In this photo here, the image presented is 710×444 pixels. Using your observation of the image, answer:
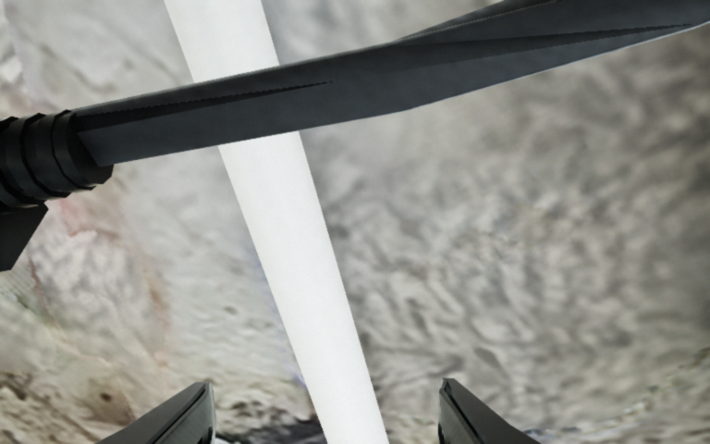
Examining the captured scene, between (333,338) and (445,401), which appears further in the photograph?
(333,338)

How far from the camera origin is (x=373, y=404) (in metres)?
0.254

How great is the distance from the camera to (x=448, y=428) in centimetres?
12.1

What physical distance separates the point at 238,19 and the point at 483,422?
0.433ft

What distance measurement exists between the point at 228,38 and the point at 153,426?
0.371 feet

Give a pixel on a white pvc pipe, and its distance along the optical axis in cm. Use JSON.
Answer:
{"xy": [314, 329], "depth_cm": 22.1}

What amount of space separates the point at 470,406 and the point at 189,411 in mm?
61

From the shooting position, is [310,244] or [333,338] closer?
[310,244]

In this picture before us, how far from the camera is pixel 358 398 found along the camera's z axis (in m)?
0.244

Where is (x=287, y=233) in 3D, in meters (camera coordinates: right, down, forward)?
(-0.025, 0.004, 0.199)

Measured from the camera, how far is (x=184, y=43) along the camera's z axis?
0.171 metres

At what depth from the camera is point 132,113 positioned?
41 mm

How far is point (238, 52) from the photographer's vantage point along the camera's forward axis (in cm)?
16.9

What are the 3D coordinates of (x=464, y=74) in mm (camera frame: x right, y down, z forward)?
(7, -10, 36)

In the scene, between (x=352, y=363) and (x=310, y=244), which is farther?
(x=352, y=363)

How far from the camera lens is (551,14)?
34 millimetres

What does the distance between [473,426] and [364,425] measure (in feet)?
0.502

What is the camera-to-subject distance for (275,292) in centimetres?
21.7
